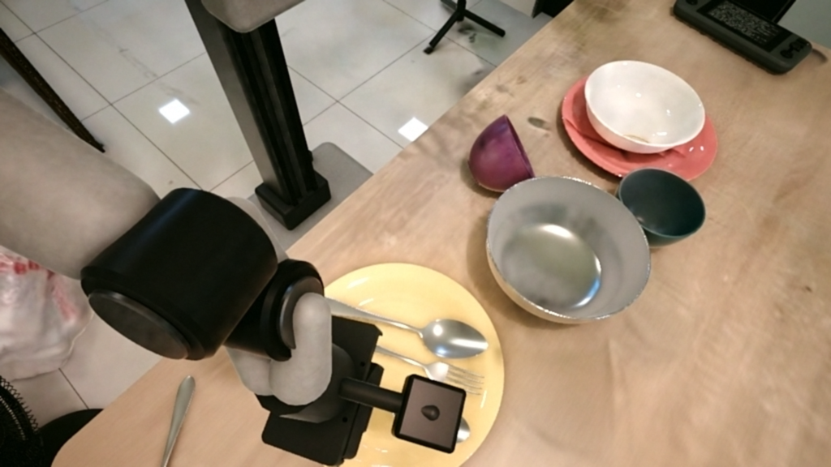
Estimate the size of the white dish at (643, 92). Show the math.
Physical size: about 16.7 cm
Opposite edges: (586, 107), (703, 107)
Size in the image = 703 - 586 = 117 px
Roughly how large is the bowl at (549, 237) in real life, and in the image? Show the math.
Physical size: about 17.3 cm
Opposite edges: (486, 249), (650, 249)
Size in the image = 650 - 486 = 164 px
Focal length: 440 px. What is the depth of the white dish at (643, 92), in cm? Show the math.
Depth = focal length * physical size / size in the image = 440 * 16.7 / 117 = 62.8 cm
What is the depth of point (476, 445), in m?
0.41
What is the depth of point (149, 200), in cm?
19.8
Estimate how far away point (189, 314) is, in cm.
17.2
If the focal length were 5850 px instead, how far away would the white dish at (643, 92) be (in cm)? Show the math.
Depth = focal length * physical size / size in the image = 5850 * 16.7 / 117 = 835.0 cm
